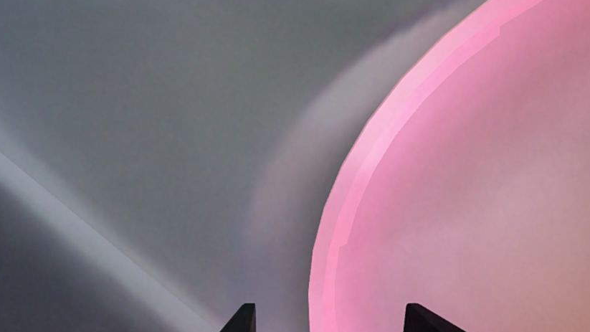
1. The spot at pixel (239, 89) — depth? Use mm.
The camera is 136 mm from the spot at pixel (239, 89).
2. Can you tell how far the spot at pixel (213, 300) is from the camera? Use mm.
Around 161 mm.
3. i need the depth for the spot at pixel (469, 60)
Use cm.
10.3 cm from the camera.
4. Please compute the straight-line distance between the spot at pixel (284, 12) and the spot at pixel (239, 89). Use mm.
About 29 mm apart.
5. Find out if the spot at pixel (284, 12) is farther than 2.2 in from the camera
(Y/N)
Y
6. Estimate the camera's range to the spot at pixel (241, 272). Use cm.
Its depth is about 15.7 cm.
